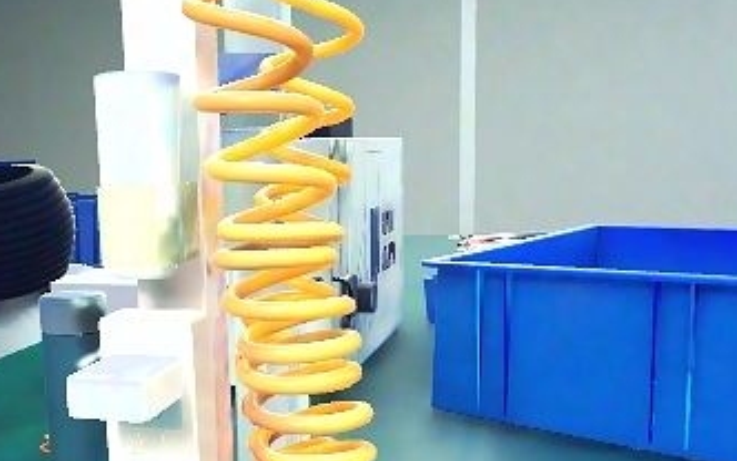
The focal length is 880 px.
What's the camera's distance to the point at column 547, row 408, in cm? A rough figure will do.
91

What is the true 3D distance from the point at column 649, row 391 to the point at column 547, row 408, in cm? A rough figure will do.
10

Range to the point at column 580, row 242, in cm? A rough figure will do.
127

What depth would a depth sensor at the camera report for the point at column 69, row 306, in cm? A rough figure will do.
73

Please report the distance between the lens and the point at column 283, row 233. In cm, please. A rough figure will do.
40

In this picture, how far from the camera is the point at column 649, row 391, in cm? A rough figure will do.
86

